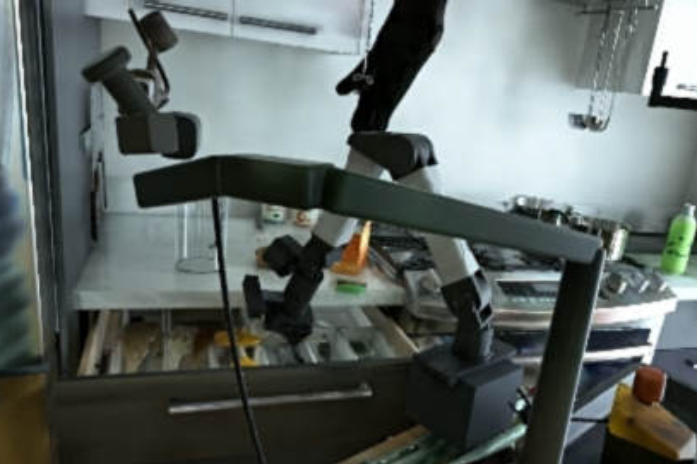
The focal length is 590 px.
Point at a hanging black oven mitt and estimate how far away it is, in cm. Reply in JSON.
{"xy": [411, 21], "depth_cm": 143.5}
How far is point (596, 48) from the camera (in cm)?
196.2
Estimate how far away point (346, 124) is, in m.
1.842
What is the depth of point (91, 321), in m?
1.224
